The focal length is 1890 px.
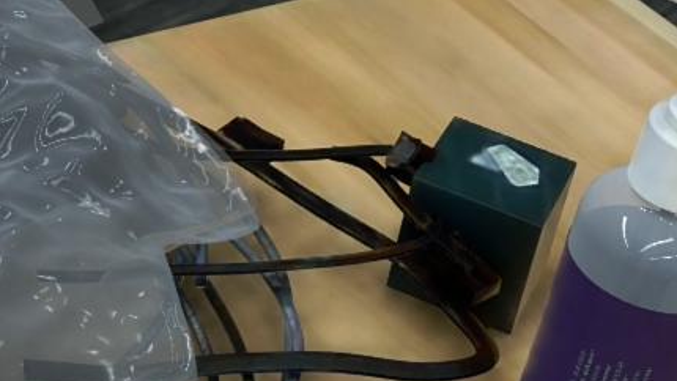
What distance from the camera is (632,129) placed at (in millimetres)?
823

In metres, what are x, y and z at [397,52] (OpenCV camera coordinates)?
(0.026, -0.061, 0.837)

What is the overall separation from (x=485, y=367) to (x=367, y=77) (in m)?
0.203

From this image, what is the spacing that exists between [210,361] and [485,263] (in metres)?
0.112

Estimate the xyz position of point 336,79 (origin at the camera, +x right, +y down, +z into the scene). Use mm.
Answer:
(-1, -48, 810)

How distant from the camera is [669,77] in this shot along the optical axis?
0.867 meters

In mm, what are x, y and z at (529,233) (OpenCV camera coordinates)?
(67, 15, 664)

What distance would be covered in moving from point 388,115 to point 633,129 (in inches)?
4.43

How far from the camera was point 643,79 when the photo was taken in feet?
2.824

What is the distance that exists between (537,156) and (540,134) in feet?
0.360

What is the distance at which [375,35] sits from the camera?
2.775ft

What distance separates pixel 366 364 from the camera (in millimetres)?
631

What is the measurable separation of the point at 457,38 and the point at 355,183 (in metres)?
0.135

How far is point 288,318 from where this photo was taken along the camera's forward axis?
0.648m

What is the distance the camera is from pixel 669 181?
1.581 feet

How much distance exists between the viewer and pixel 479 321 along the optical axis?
0.667 metres

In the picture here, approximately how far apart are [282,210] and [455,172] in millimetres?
81

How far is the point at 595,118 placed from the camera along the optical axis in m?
0.825
